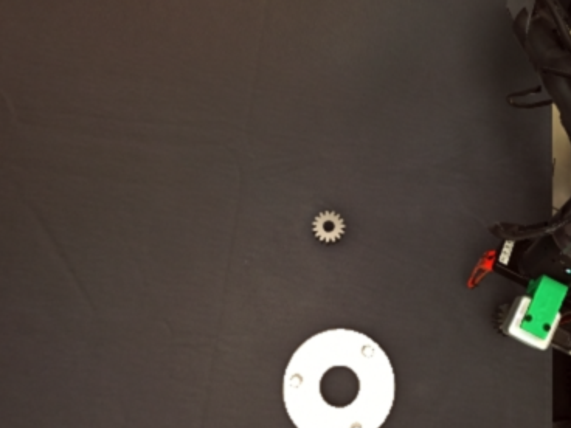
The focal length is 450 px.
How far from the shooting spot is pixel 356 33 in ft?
2.25

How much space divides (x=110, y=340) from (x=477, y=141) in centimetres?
55.5

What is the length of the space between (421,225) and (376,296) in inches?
4.61

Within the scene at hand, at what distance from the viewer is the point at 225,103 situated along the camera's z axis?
66.8cm

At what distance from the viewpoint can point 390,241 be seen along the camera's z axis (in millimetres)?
594

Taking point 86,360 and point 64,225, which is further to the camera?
point 64,225

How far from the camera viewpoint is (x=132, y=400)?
569mm

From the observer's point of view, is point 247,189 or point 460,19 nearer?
point 247,189

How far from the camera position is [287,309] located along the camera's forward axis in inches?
22.90

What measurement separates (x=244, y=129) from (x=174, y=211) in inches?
5.80

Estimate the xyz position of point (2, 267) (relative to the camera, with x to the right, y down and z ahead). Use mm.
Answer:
(-343, 69, 628)

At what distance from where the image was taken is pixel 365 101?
2.142ft

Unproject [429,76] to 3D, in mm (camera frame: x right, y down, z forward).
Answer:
(216, -205, 656)

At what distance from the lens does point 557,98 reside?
36.1 centimetres

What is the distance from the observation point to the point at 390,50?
0.67m

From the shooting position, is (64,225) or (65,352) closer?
(65,352)

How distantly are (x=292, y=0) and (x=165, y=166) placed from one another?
1.035 ft
